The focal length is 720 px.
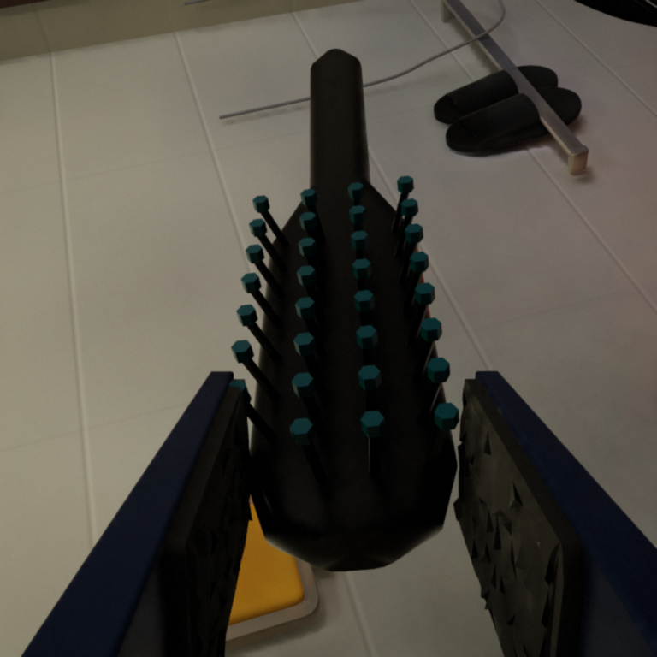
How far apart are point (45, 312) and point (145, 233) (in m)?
0.232

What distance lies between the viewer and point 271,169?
141.3 cm

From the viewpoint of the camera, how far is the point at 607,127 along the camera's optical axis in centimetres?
146.5

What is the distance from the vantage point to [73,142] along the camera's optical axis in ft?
4.904

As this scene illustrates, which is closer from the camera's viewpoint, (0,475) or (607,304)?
(0,475)

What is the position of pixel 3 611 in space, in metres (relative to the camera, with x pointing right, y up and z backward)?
(-0.396, -0.344, -0.875)

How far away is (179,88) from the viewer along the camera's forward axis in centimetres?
161.3

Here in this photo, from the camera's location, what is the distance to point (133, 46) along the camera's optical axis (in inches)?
68.50

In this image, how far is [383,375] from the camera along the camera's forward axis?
12.6 cm

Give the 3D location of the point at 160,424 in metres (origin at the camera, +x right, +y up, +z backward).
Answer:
(-0.243, -0.139, -1.040)

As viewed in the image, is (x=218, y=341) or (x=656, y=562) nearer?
(x=656, y=562)

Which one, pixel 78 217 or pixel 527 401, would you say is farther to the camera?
pixel 78 217

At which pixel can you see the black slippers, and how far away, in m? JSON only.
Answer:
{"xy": [517, 126], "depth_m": 1.402}

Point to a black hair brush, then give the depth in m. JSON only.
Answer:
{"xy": [317, 445], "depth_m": 0.116}

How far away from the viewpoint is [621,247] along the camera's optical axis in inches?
48.82

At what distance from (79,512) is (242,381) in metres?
0.932

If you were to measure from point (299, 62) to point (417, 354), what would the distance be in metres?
1.659

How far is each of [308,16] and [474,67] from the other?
1.517ft

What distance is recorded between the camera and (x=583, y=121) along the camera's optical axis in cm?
147.9
